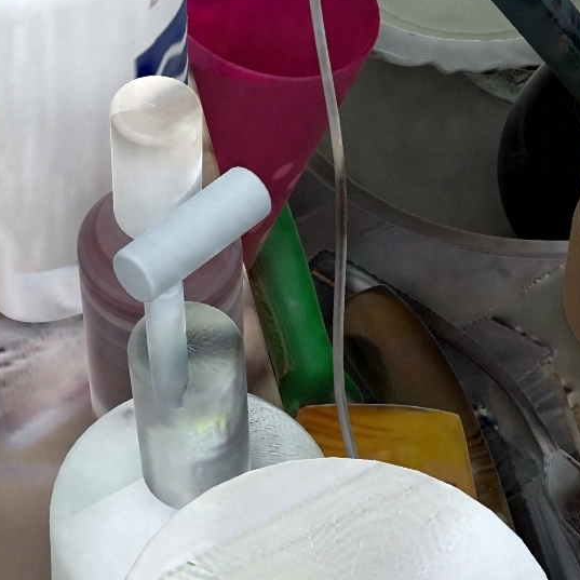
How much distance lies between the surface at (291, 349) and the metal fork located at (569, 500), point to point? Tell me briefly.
11.7 centimetres
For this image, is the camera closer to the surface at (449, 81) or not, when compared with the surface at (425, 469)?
No.
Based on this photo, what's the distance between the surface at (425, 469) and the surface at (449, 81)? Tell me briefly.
About 40.6 centimetres.
